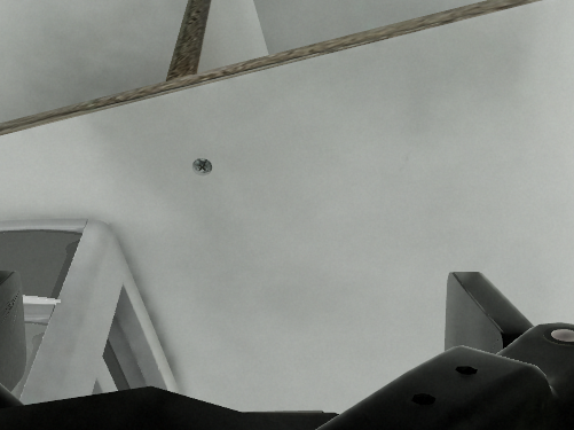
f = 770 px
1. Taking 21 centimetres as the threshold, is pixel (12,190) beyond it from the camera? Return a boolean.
true
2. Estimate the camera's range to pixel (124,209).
That's 31.3 centimetres.
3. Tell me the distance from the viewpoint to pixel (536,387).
The depth is 8.8 centimetres.
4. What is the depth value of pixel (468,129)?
Roughly 29.7 centimetres.
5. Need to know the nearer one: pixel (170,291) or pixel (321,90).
pixel (321,90)
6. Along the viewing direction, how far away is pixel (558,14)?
It's roughly 27.4 centimetres from the lens.
